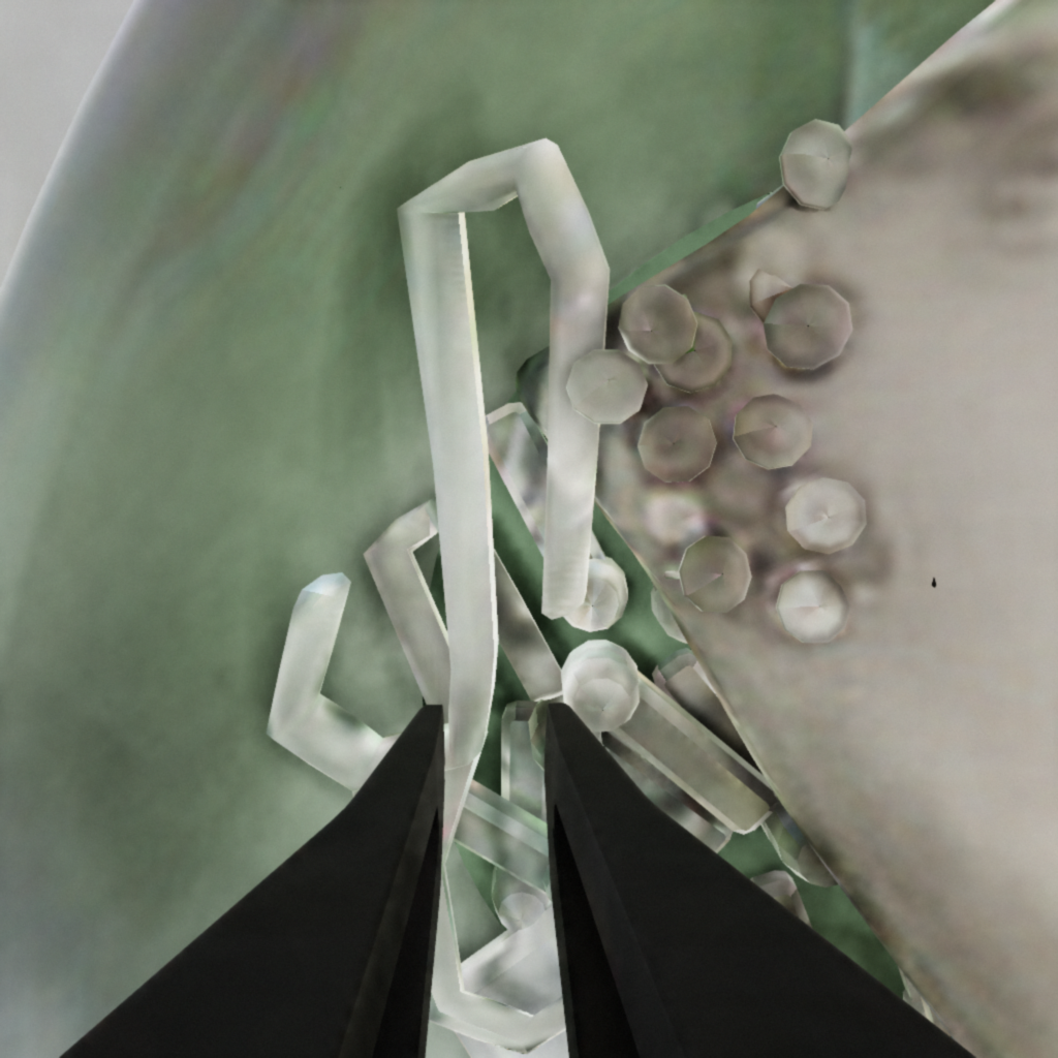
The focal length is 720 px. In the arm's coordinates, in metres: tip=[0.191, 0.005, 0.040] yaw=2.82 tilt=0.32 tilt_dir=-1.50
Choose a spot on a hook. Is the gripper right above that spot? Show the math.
Hook: pixel (460, 550)
Where the gripper would land: (517, 646)
Error right in the picture ~ -0.006 m
Error up in the picture ~ 0.028 m
Picture right, in the arm's axes = (cos(yaw), sin(yaw)) = (cos(2.82), sin(2.82)) = (-0.949, 0.316)
Picture up, in the arm's axes = (-sin(yaw), cos(yaw)) = (-0.316, -0.949)
Move = error right * picture right + error up * picture up = -0.006 * (-0.949, 0.316) + 0.028 * (-0.316, -0.949) = (-0.003, -0.028) m
New position = tip + move = (0.191, 0.005) + (-0.003, -0.028) = (0.188, -0.023) m
Distance to move = sqrt((-0.003)**2 + (-0.028)**2) = 0.028 m
Lined up (within 0.02 m)? 0.028 >= 0.02, so no
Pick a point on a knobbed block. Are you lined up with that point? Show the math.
Knobbed block: pixel (616, 690)
Where the gripper would land: (517, 646)
Error right in the picture ~ 0.019 m
Error up in the picture ~ 0.003 m
Picture right, in the arm's axes = (cos(yaw), sin(yaw)) = (cos(2.82), sin(2.82)) = (-0.949, 0.316)
Picture up, in the arm's axes = (-sin(yaw), cos(yaw)) = (-0.316, -0.949)
Move = error right * picture right + error up * picture up = 0.019 * (-0.949, 0.316) + 0.003 * (-0.316, -0.949) = (-0.019, 0.003) m
New position = tip + move = (0.191, 0.005) + (-0.019, 0.003) = (0.172, 0.008) m
Distance to move = sqrt((-0.019)**2 + 0.003**2) = 0.019 m
Lined up (within 0.02 m)? 0.019 < 0.02, so yes
